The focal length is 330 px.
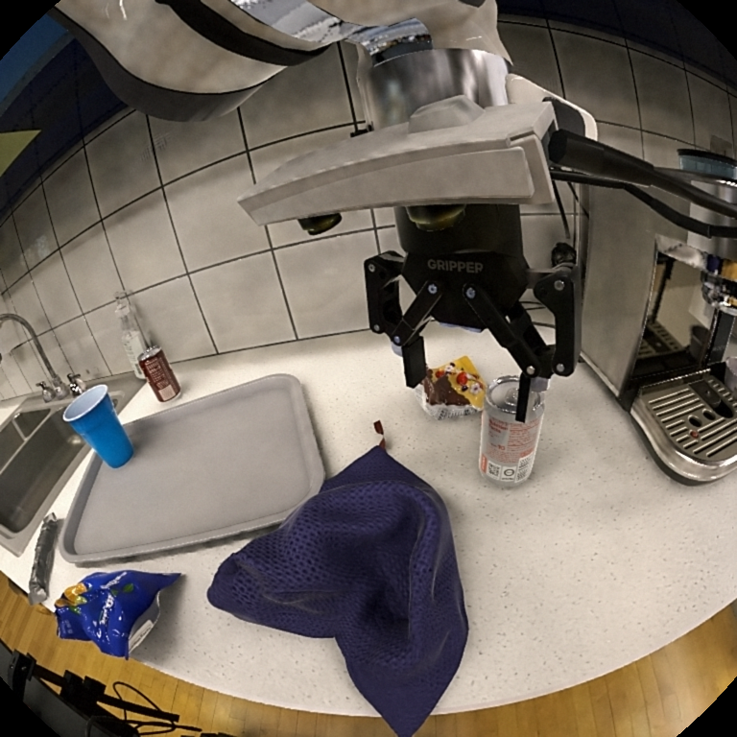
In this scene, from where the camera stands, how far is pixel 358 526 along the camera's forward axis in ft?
0.69

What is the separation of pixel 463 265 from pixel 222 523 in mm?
347

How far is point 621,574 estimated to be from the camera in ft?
0.61

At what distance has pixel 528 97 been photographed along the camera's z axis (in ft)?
0.36

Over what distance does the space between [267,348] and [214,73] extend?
0.63 meters

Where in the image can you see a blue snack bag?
[85, 610]

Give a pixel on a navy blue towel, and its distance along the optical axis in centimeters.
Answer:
(393, 634), 17.6 centimeters

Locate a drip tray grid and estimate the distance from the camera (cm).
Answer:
[659, 395], 28.9 cm

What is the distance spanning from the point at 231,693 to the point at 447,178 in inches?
13.74

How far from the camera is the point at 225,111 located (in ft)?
0.43

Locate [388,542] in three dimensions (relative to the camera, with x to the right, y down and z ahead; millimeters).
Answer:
(15, 133, 229)

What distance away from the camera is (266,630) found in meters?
0.21

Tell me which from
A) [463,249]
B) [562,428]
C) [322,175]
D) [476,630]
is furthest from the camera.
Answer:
[562,428]

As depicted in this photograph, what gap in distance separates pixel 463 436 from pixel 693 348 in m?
0.35

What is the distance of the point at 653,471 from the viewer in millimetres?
258

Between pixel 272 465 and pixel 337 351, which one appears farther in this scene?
pixel 337 351

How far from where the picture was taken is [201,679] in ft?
0.54

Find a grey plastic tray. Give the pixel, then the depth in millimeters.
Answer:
(181, 460), 418 millimeters

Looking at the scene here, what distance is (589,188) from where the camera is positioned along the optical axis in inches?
12.55

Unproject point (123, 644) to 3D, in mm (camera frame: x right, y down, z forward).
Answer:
(-211, 237, 155)

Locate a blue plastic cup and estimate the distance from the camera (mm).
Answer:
(90, 416), 358 mm

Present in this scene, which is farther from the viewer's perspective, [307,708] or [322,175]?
[307,708]
